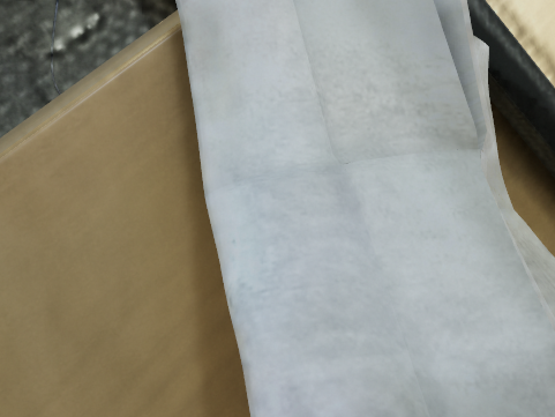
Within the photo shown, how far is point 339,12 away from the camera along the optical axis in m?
0.185

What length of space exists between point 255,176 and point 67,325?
0.072 metres

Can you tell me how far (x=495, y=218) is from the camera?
175 mm

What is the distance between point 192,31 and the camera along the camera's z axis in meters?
0.186

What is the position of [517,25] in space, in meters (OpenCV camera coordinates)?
(0.093, -0.071, 0.284)

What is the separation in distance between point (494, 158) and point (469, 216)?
0.077 meters

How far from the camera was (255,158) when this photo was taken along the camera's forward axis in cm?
17.1

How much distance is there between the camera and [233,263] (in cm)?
15.6

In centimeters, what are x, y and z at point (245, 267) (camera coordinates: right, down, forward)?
(-0.7, 1.2, 15.4)

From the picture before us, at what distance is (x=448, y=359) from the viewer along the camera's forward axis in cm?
15.1

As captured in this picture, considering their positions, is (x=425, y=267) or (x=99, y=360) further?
(x=99, y=360)

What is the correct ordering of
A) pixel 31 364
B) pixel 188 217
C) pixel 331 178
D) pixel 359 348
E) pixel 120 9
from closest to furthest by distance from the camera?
pixel 359 348
pixel 331 178
pixel 31 364
pixel 188 217
pixel 120 9

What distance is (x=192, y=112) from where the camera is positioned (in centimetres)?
21.4

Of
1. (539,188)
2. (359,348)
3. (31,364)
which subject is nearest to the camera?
(359,348)

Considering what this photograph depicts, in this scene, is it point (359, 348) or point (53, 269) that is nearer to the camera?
point (359, 348)

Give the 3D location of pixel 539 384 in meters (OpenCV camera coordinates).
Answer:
(0.055, 0.037, 0.154)

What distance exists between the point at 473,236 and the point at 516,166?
132 millimetres

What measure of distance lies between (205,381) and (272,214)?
0.273 feet

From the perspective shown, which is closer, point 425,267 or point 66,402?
point 425,267

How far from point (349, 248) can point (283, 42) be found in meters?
0.056

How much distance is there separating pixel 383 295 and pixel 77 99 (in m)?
0.099

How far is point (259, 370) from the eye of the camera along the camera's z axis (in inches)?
5.49

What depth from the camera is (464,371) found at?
0.151 meters
